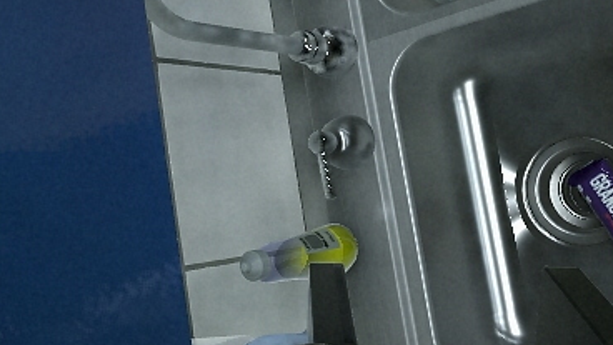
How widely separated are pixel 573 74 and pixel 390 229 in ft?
0.826

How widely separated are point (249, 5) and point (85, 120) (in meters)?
0.707

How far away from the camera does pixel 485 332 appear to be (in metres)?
0.900

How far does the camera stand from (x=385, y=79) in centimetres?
85.9

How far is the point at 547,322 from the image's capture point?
0.162 metres

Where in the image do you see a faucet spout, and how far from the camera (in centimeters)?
[212, 34], 71.5 centimeters

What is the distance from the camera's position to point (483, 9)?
793mm

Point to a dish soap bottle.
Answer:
(289, 267)

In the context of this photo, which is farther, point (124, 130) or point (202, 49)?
point (202, 49)

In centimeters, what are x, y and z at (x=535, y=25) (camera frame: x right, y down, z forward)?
(23.2, -14.9, 83.5)

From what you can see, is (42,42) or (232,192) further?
(232,192)

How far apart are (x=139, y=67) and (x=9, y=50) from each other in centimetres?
4.5

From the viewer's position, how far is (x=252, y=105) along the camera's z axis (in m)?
0.878

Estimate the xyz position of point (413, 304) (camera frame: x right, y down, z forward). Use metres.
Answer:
(0.110, 0.135, 0.847)

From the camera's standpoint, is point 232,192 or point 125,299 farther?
point 232,192

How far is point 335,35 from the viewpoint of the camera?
849 millimetres

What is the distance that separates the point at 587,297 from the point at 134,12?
15.5 centimetres

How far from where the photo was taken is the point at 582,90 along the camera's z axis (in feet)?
2.833

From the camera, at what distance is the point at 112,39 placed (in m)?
0.233
